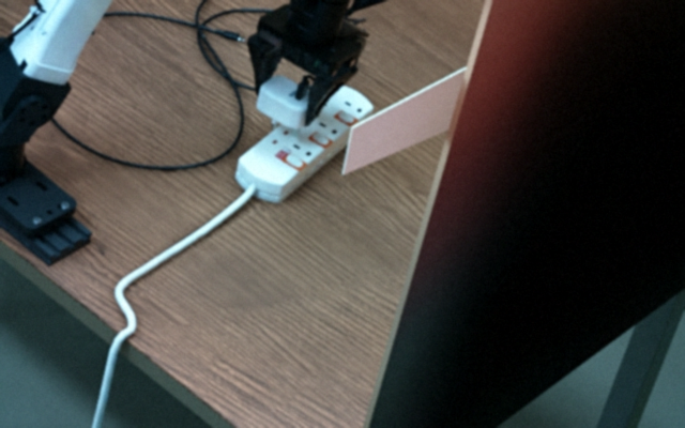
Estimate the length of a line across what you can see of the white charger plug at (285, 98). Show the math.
True span ≈ 5.7 cm
Edge pixels: (273, 129), (292, 81)
Span in pixels = √((292 − 273)² + (129 − 81)²) = 52 px
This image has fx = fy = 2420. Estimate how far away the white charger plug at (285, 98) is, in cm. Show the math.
Depth = focal length × true span ÷ span in pixels = 2420 × 5.7 ÷ 52 = 265.3 cm
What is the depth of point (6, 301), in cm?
351.1
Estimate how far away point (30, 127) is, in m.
2.49
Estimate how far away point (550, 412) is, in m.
3.55
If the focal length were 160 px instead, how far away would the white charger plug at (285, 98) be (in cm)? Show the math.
Depth = focal length × true span ÷ span in pixels = 160 × 5.7 ÷ 52 = 17.5 cm
